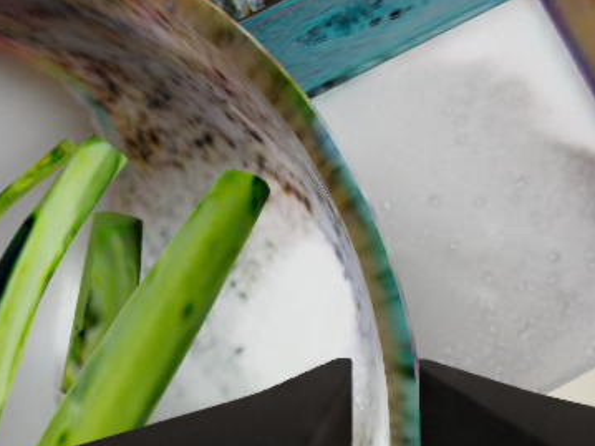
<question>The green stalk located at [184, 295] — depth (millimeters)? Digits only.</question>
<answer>102</answer>
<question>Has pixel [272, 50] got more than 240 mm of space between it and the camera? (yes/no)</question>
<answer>no</answer>
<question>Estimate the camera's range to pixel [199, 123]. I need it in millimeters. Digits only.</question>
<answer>130</answer>
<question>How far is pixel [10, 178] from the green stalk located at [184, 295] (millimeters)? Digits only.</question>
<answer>77</answer>
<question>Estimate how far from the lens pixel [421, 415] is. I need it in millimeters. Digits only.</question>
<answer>58</answer>
